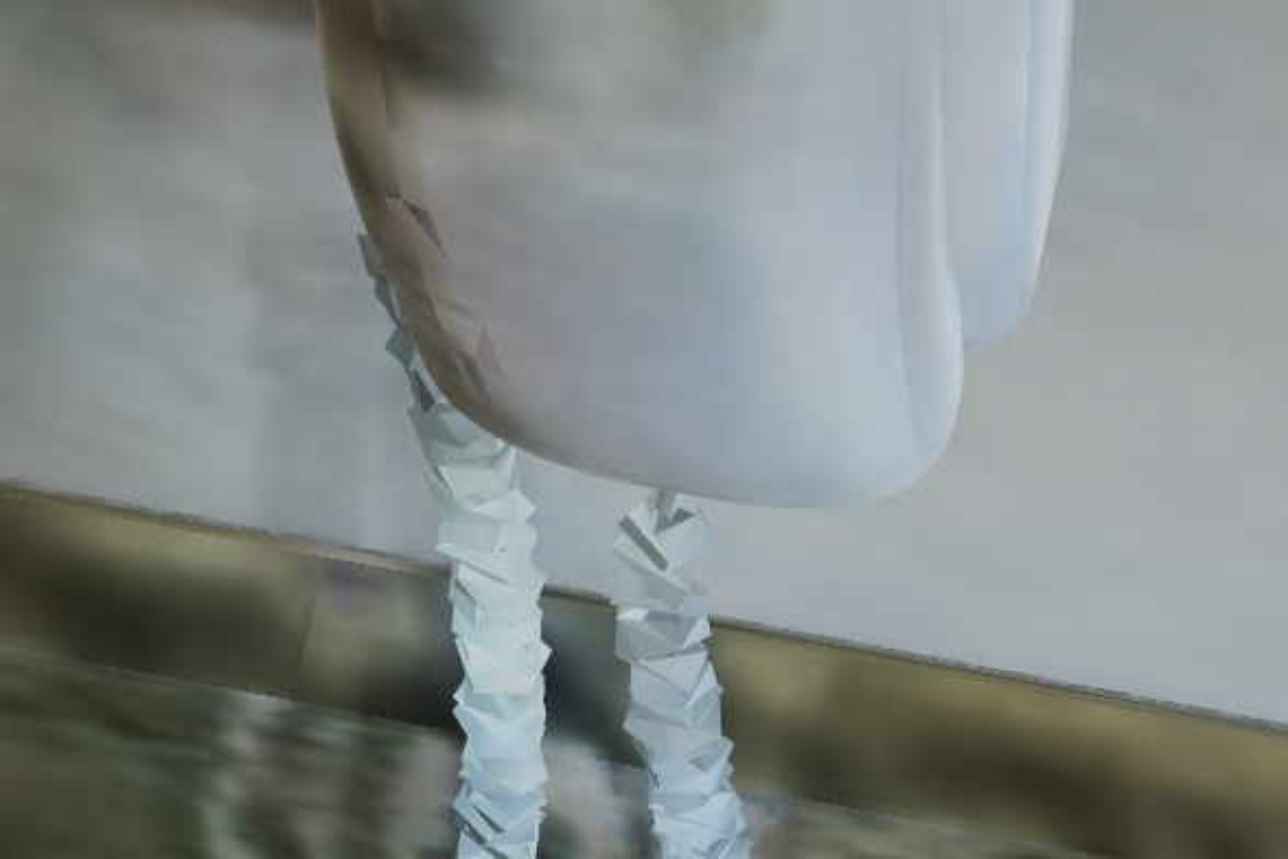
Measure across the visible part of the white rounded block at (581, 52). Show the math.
Actual size ≈ 5.7 cm
Opposite edges: (319, 52), (948, 52)
Apparent size = 948 - 319 = 629 px
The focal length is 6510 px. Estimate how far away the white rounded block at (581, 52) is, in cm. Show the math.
Depth = focal length * actual size / apparent size = 6510 * 5.7 / 629 = 59.0 cm
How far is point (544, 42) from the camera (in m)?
0.563
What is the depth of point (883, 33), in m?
0.558
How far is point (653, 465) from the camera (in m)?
0.672
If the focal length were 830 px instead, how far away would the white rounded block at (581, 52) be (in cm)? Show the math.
Depth = focal length * actual size / apparent size = 830 * 5.7 / 629 = 7.5 cm
